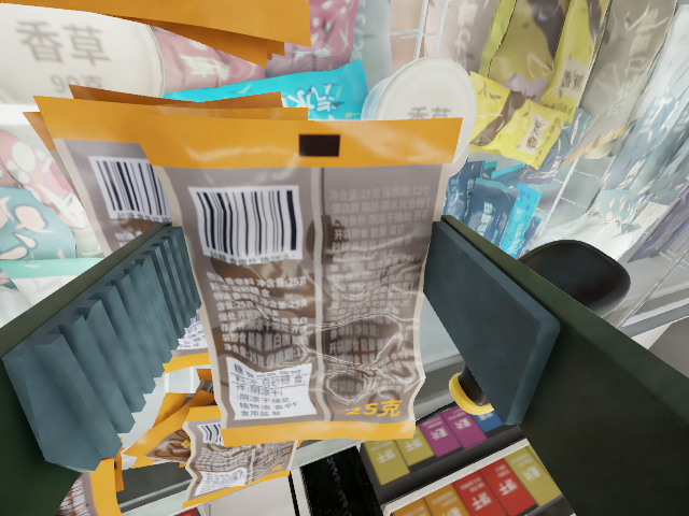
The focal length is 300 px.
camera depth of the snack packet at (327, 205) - 74mm
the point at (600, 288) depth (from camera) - 187mm
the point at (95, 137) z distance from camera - 86mm
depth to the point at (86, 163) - 88mm
